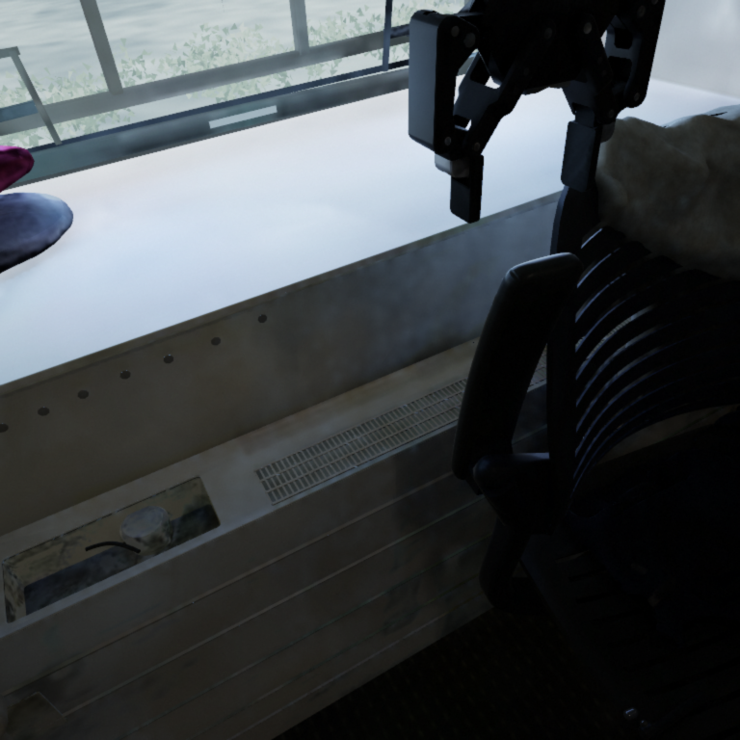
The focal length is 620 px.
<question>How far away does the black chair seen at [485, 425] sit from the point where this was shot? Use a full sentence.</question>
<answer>Seen from the camera, the black chair seen at [485, 425] lies at a depth of 50.0cm.</answer>
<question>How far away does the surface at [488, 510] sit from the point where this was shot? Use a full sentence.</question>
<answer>Seen from the camera, the surface at [488, 510] lies at a depth of 80.8cm.</answer>
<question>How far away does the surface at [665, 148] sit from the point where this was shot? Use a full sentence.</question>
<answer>Seen from the camera, the surface at [665, 148] lies at a depth of 51.2cm.</answer>
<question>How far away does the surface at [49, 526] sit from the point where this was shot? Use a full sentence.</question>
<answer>Seen from the camera, the surface at [49, 526] lies at a depth of 61.2cm.</answer>
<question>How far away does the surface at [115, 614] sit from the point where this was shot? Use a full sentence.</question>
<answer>Seen from the camera, the surface at [115, 614] lies at a depth of 57.4cm.</answer>
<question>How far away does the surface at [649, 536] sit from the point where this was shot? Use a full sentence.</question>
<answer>Seen from the camera, the surface at [649, 536] lies at a depth of 64.5cm.</answer>
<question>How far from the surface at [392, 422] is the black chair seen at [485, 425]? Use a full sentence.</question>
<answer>From the black chair seen at [485, 425] to the surface at [392, 422] it is 19.6cm.</answer>
